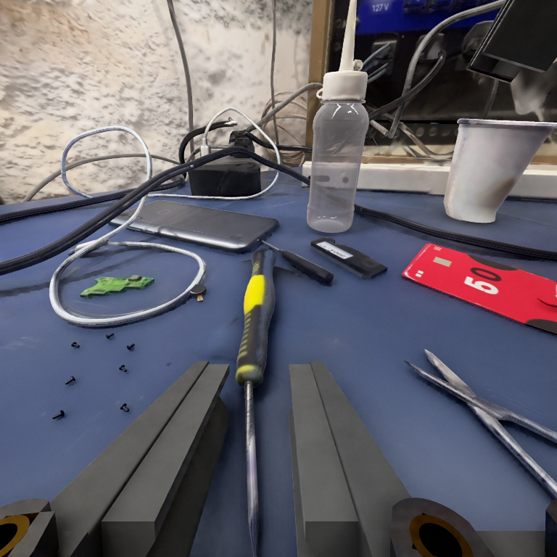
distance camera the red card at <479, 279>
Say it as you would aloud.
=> One hundred sixty-six millimetres
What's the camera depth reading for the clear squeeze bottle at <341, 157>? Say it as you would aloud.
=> One hundred ninety-nine millimetres
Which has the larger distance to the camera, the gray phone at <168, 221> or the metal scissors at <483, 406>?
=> The gray phone
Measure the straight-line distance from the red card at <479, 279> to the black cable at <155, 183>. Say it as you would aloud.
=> Two hundred thirty-eight millimetres
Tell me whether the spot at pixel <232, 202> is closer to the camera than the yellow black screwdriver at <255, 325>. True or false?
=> False
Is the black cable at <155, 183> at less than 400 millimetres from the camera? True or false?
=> True
